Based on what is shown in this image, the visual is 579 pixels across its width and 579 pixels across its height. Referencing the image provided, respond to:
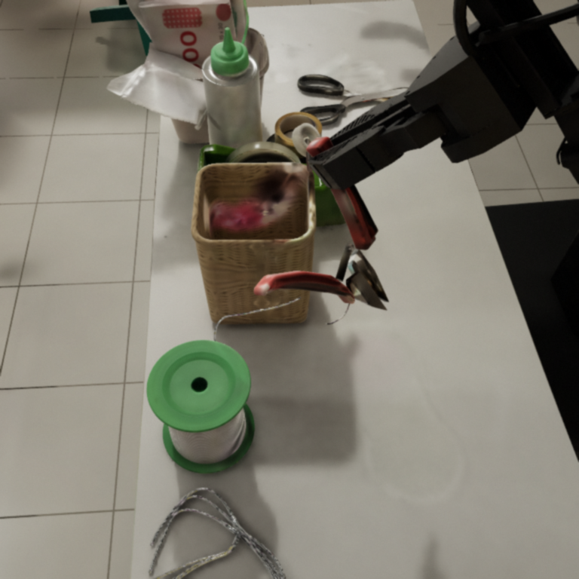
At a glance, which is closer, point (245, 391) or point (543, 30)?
point (543, 30)

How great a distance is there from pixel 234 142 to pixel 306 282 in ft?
1.240

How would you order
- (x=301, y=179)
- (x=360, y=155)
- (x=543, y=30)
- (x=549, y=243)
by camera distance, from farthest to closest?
(x=549, y=243) → (x=301, y=179) → (x=360, y=155) → (x=543, y=30)

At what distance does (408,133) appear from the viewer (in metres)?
0.404

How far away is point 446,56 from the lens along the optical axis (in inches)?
15.16

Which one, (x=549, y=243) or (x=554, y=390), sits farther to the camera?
(x=549, y=243)

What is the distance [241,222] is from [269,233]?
0.040 metres

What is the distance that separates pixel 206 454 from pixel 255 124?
0.423m

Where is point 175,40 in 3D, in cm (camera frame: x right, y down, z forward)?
(-15.3, -33.4, 83.3)

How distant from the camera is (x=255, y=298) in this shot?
2.309 ft

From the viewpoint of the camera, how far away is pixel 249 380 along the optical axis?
59.1 cm

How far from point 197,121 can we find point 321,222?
0.683 ft

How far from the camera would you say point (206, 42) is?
83.9 cm

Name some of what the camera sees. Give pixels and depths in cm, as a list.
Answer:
- black handled scissors (338, 108): 97.2 cm
- white packet (142, 85): 78.7 cm

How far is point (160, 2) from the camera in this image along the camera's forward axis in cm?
80.9

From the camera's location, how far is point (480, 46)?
0.352 meters

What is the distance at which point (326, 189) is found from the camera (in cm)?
79.9

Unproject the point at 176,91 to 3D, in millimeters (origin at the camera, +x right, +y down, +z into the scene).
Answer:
(-146, -255, 799)
